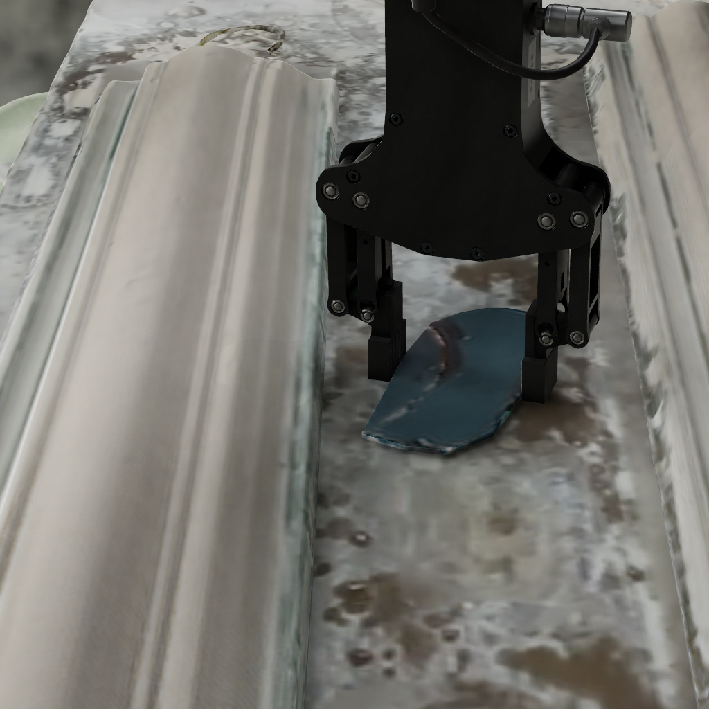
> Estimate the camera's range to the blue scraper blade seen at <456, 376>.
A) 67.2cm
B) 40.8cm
A
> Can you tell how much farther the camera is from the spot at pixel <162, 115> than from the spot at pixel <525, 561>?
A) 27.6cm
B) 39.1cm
A
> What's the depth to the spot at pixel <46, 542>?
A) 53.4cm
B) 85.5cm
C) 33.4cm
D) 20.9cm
A
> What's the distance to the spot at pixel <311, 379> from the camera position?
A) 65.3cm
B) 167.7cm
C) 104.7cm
A
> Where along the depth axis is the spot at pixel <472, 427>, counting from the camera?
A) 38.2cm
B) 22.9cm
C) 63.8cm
C
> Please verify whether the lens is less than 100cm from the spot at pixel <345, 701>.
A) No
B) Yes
B
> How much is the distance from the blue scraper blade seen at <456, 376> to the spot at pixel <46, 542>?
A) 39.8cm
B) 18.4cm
B
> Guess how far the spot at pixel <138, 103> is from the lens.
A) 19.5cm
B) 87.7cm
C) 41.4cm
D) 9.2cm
B
